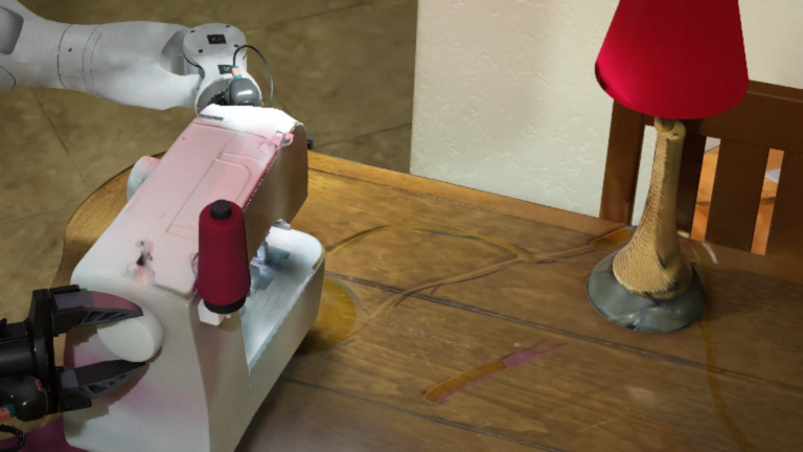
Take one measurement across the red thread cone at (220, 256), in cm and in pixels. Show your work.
True span ≈ 4.8 cm
Opposite edges: (197, 256), (247, 256)
Span in the image = 247 − 197 = 50 px
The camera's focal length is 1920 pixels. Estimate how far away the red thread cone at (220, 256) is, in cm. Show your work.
Depth = focal length × true span ÷ span in the image = 1920 × 4.8 ÷ 50 = 184.3 cm
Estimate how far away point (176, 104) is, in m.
2.347
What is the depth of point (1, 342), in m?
1.815
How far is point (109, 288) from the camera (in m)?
1.872
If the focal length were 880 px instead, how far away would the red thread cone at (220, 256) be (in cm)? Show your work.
Depth = focal length × true span ÷ span in the image = 880 × 4.8 ÷ 50 = 84.5 cm
